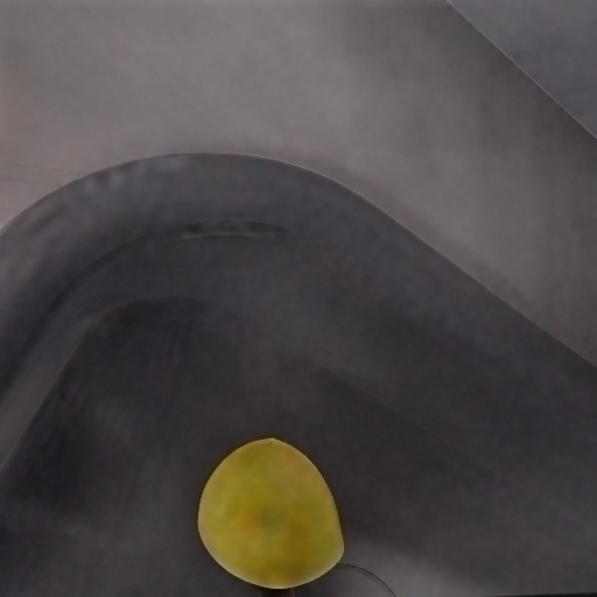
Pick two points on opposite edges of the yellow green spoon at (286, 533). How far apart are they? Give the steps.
Real size ≈ 3.2 cm
Edges: (218, 465), (325, 573)
Apparent size = sqrt((325 - 218)^2 + (573 - 465)^2) = 152 px
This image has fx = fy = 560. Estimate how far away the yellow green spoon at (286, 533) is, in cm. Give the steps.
Distance = focal length * real size / apparent size = 560 * 3.2 / 152 = 11.8 cm
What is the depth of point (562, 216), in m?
0.118
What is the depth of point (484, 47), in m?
0.113
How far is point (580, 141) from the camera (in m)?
0.121
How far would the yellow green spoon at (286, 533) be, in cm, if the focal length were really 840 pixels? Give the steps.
Distance = focal length * real size / apparent size = 840 * 3.2 / 152 = 17.7 cm
